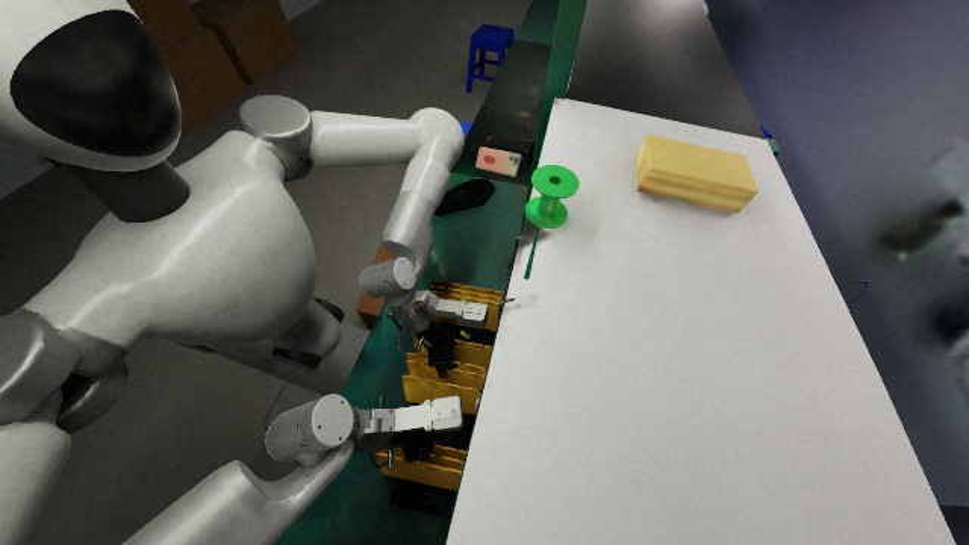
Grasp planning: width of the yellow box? 105 mm
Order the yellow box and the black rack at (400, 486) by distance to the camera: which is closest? the yellow box
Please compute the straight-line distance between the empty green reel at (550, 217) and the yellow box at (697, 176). 241 mm
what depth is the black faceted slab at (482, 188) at 1169 mm
